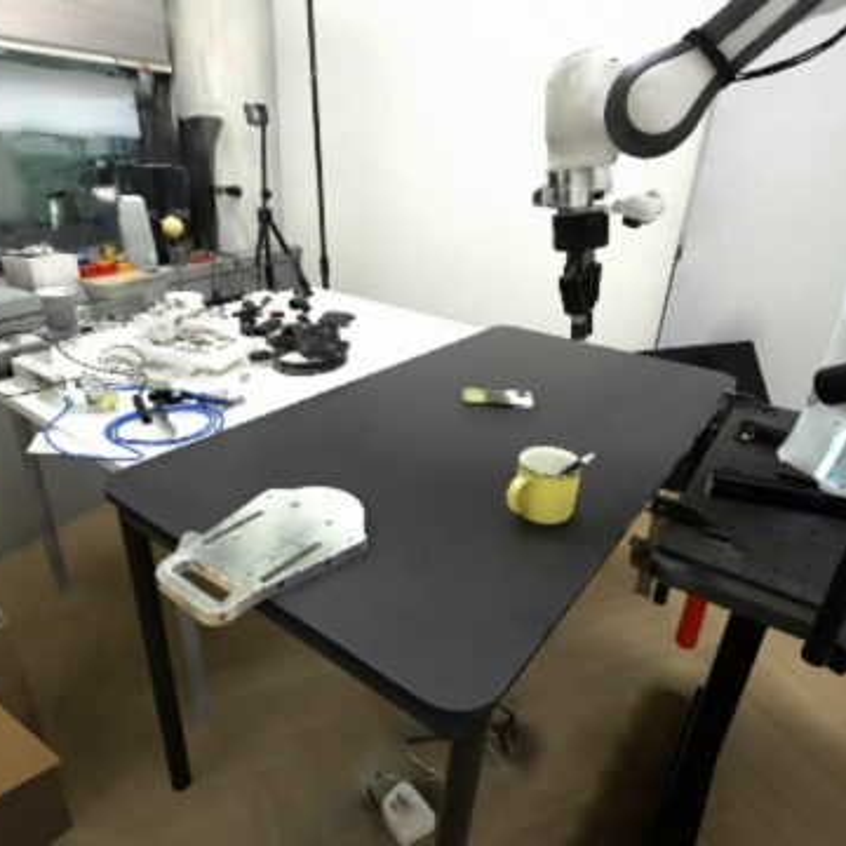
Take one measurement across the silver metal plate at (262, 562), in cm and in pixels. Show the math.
Real size ≈ 28.5 cm
Edges: (168, 596), (357, 499)
Size in pixels = √((357 − 168)² + (596 − 499)²) = 212 px
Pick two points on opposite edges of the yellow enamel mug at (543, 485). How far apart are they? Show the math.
Real size ≈ 12.2 cm
Edges: (535, 521), (554, 446)
Size in pixels = √((554 − 535)² + (521 − 446)²) = 77 px
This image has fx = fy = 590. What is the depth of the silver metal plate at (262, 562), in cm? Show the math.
Depth = focal length × real size / size in pixels = 590 × 28.5 / 212 = 79.3 cm
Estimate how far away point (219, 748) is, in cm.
131.6
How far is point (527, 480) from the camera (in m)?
0.835
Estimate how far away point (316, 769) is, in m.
1.281
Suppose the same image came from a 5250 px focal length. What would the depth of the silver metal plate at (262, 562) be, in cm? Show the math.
Depth = focal length × real size / size in pixels = 5250 × 28.5 / 212 = 705.8 cm
